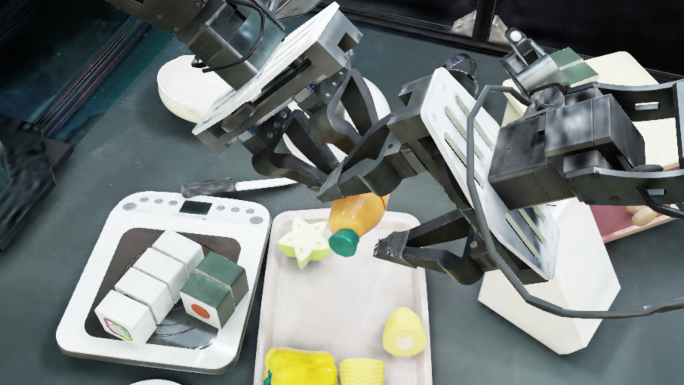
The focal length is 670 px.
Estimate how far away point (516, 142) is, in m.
0.386
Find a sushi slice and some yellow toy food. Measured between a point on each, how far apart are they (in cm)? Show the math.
Sushi slice: at (214, 309), depth ≈ 53.9 cm
Yellow toy food: at (398, 338), depth ≈ 57.3 cm
Difference across the image ≈ 15.3 cm
Depth difference = 57.3 − 53.9 = 3.4 cm
Straight-line distance = √(difference across the image² + depth difference²) = √(15.3² + 3.4²) = 15.7 cm
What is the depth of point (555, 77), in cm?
41.5
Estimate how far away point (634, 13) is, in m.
0.794
